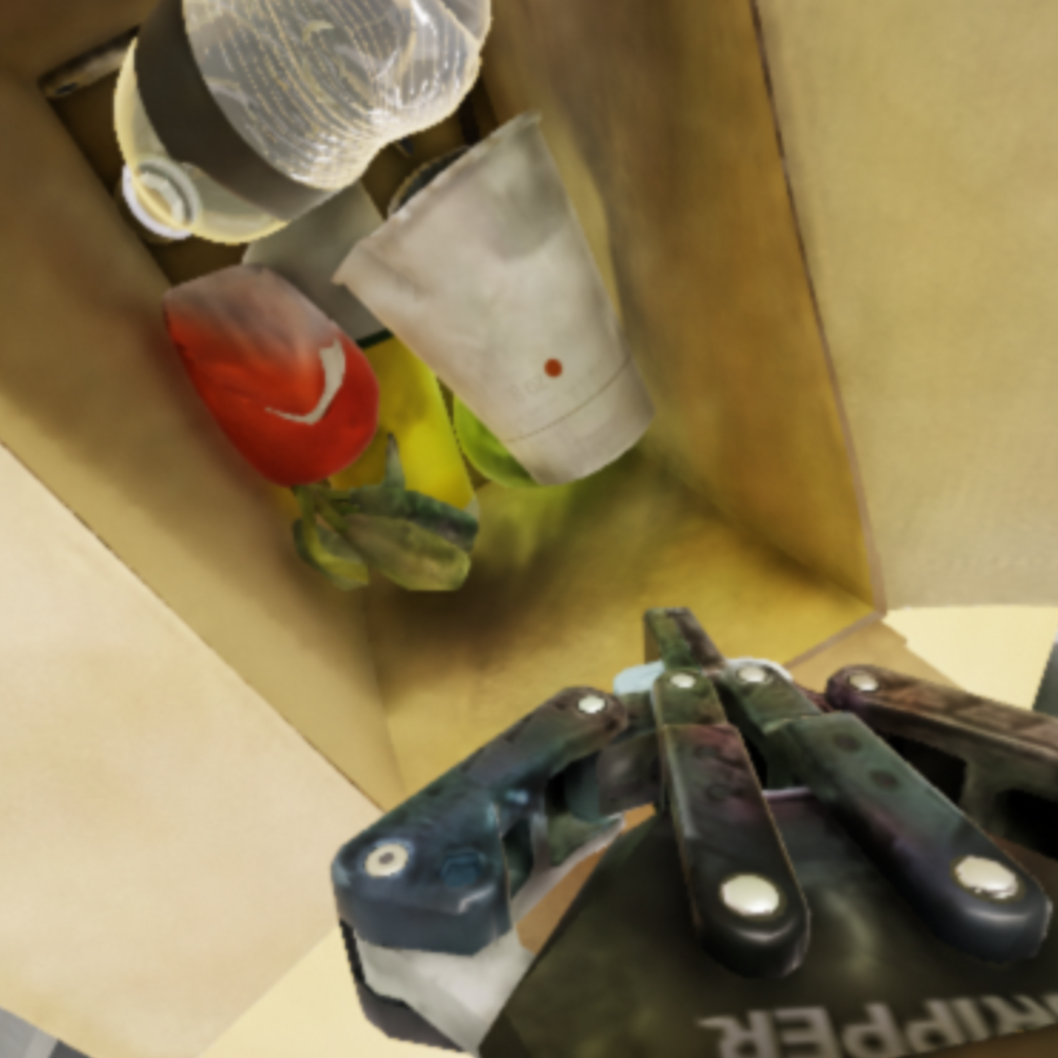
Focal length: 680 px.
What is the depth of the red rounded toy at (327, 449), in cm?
24.6
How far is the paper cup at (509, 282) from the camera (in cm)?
22.7
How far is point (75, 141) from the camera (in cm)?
27.1
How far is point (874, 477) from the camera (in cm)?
18.4
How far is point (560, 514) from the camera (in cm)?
33.1
